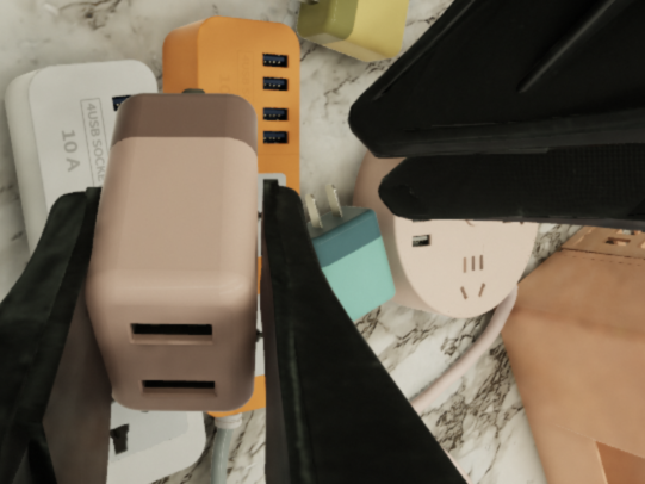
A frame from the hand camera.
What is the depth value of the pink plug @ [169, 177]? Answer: approximately 11.6 centimeters
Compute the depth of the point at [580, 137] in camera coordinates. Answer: approximately 15.4 centimeters
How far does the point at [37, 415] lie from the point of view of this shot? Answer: approximately 8.7 centimeters
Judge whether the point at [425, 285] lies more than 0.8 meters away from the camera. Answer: no
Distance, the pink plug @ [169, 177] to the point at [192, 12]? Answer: approximately 20.6 centimeters
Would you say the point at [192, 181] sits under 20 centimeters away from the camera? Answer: yes
